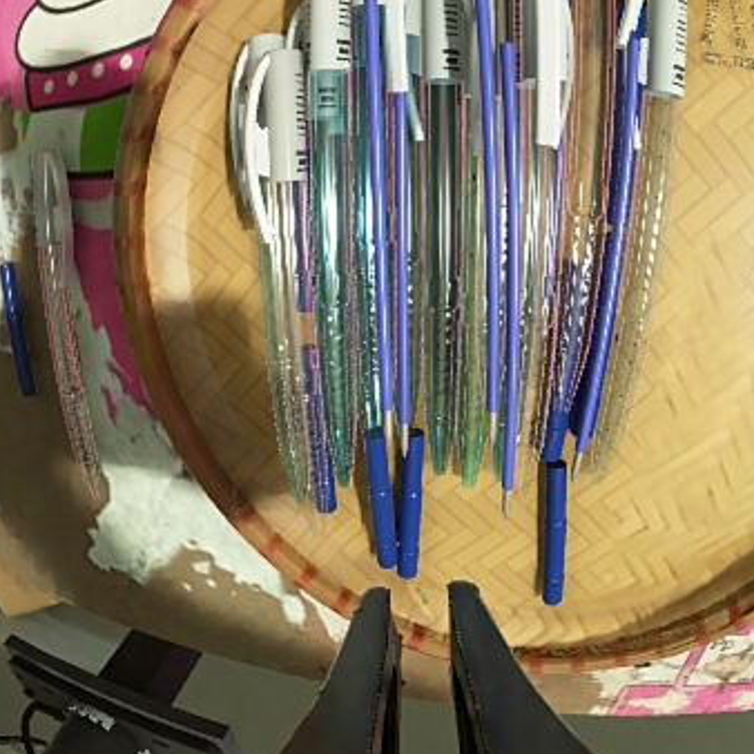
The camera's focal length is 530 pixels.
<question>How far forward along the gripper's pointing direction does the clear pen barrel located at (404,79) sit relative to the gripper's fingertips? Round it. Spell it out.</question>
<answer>Seven centimetres.</answer>
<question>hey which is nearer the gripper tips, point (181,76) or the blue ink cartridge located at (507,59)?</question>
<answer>The blue ink cartridge located at (507,59).</answer>
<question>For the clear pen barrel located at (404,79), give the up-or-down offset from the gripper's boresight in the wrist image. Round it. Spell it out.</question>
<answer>Up nine centimetres.</answer>
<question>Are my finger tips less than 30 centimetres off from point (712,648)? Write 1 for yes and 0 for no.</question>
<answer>1</answer>
